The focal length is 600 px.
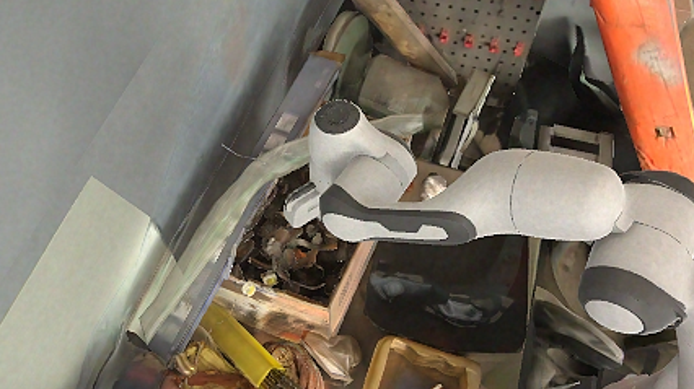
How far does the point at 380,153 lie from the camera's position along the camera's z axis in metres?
0.908

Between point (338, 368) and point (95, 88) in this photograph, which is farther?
point (338, 368)

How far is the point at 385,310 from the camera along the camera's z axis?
1220 millimetres

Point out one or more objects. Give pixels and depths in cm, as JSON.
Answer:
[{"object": "long blue-grey box", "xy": [210, 277], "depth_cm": 102.0}, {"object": "cut open yellow jug", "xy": [411, 363], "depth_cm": 121.2}, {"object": "long translucent plastic sleeve", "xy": [297, 150], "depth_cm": 110.0}]

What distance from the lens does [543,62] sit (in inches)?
83.10

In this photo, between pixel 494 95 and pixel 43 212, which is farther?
pixel 494 95

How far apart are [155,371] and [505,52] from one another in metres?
1.377

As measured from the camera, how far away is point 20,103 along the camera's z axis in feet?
1.983

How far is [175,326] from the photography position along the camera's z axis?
0.985 meters

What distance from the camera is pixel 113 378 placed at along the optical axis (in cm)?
92.6

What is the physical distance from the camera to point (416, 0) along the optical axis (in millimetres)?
1768

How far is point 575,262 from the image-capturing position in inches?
78.28

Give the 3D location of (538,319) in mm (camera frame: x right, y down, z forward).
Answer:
(485, 318, 1502)

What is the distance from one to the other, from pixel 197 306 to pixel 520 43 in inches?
50.02

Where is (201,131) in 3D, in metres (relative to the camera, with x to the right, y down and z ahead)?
(-0.257, -0.111, 1.072)

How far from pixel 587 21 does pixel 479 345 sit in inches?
50.62

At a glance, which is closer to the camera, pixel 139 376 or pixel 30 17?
pixel 30 17

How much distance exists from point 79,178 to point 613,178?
63.8 centimetres
